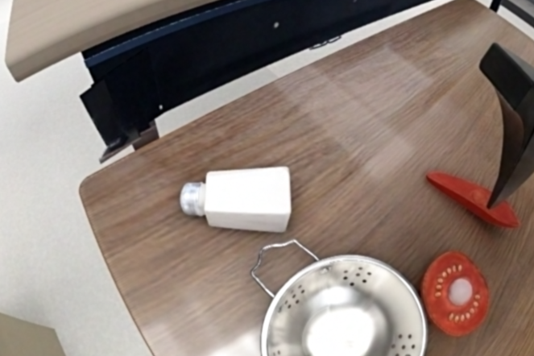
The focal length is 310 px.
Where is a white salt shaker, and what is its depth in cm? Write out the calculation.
Location: (251, 192)
Endpoints: (180, 199), (290, 199)
Size in pixels = 290 - 180 = 110 px
Real size ≈ 7.5 cm
Depth = focal length * real size / size in pixels = 310 * 7.5 / 110 = 21.1 cm
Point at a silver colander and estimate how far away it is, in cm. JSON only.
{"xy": [376, 331], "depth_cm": 15.7}
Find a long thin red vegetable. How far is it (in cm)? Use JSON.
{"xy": [472, 197], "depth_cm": 20.8}
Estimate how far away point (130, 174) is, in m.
0.25
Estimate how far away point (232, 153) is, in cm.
26.1
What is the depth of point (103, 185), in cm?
24.1
